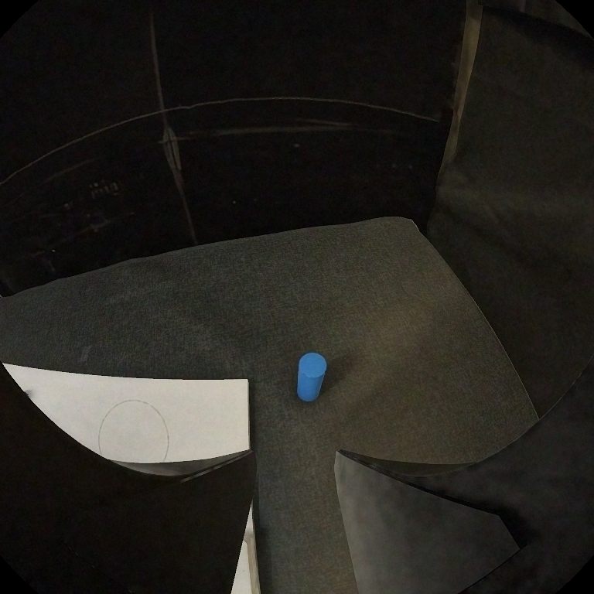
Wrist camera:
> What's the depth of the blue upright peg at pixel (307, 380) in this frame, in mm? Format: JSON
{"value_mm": 151}
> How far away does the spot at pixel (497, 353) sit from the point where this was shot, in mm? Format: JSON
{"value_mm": 206}
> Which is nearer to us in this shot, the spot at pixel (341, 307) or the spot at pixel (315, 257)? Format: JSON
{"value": "spot at pixel (341, 307)"}
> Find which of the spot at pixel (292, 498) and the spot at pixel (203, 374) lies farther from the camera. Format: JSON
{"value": "spot at pixel (203, 374)"}
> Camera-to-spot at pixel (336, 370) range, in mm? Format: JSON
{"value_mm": 200}
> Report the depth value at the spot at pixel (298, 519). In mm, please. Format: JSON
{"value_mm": 132}
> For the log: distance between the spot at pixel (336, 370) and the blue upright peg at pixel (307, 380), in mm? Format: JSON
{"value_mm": 55}
